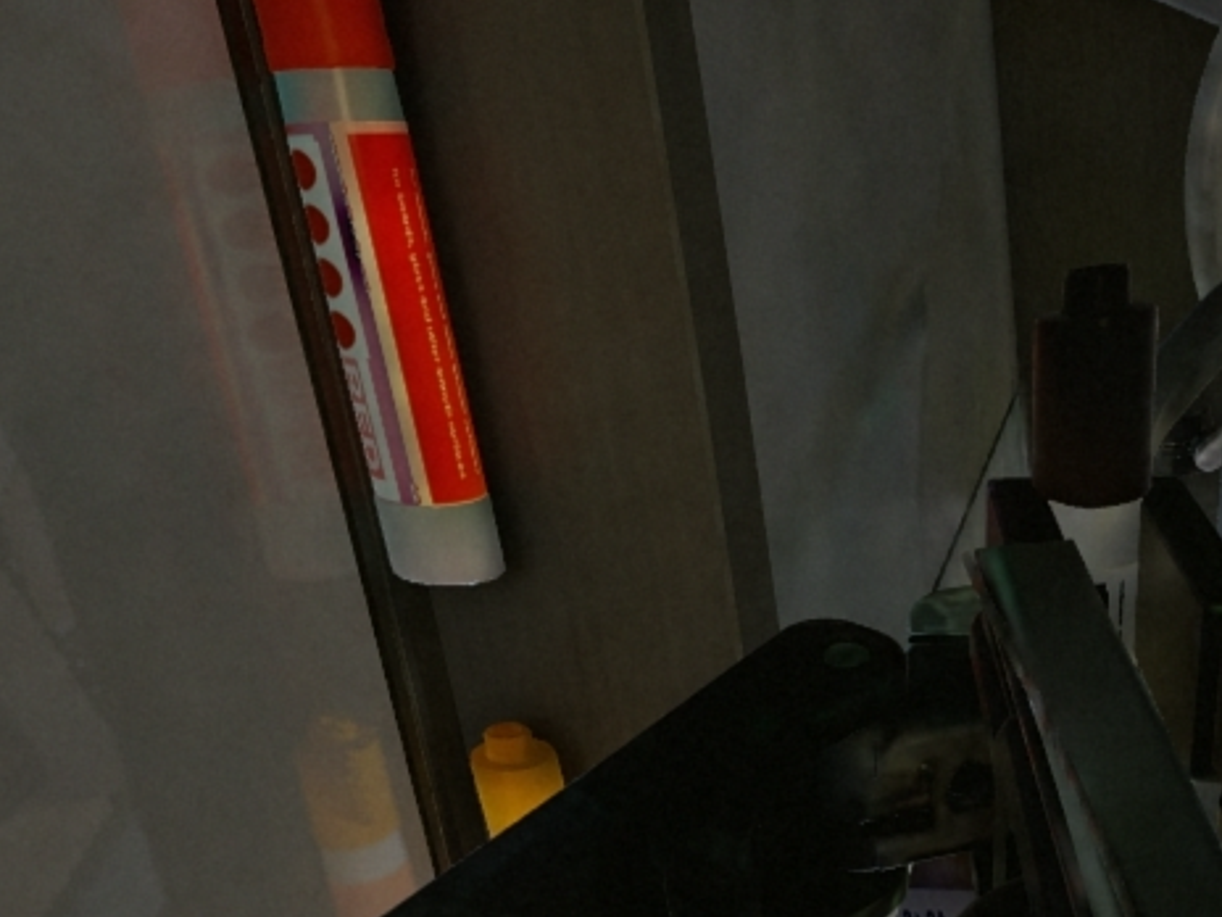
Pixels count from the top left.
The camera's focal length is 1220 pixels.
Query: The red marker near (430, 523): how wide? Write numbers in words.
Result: Two centimetres
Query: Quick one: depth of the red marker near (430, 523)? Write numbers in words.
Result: Twenty-three centimetres
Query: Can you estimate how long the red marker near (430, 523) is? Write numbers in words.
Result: Ten centimetres
